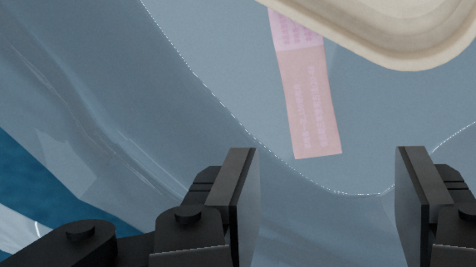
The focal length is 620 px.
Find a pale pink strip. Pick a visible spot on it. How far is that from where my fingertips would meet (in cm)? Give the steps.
Where the fingertips would meet: at (327, 191), depth ≈ 15.5 cm
Pale pink strip: at (320, 123), depth ≈ 23.0 cm
Ahead = object depth - fingertip depth = 23.0 - 15.5 = 7.5 cm
Right of the fingertips ≈ 0.0 cm
Down from the fingertips ≈ -1.0 cm
Distance = sqrt(ahead^2 + right^2 + down^2) = sqrt(7.5^2 + 0.0^2 + (-1.0)^2) = 7.6 cm
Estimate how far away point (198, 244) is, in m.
0.106
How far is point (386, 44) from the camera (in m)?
0.193
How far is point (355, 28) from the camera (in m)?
0.192
